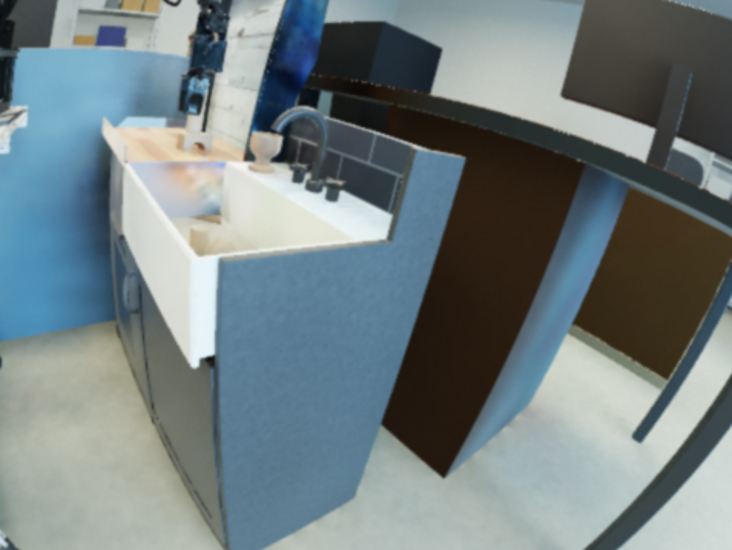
lens-to-wooden cup at pixel (270,146) distance (cm): 55.1
the surface at (278,126) camera depth (cm): 44.6
the surface at (141,140) observed depth (cm): 64.8
depth of the surface at (106,483) (cm): 55.3
Euclidean the surface at (674,109)–the wooden cup at pixel (270,146) (cm): 86.6
the surface at (674,109) compared to the surface at (622,530), nearer: surface at (622,530)
